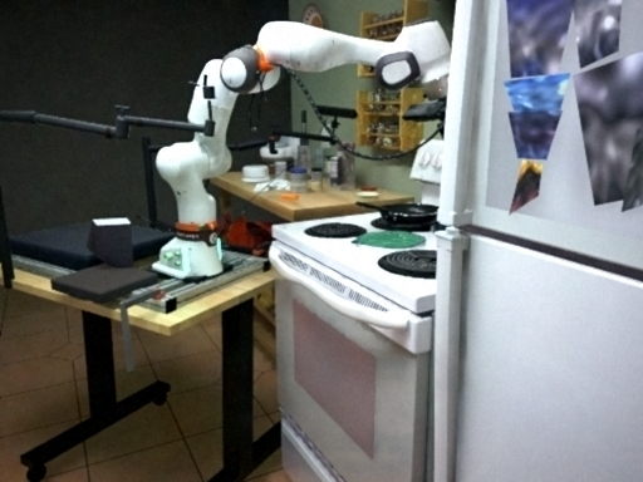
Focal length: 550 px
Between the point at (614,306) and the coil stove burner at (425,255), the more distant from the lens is the coil stove burner at (425,255).
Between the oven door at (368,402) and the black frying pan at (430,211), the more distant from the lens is the black frying pan.
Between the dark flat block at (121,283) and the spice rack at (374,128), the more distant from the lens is the spice rack.
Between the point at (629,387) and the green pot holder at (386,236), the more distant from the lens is the green pot holder at (386,236).
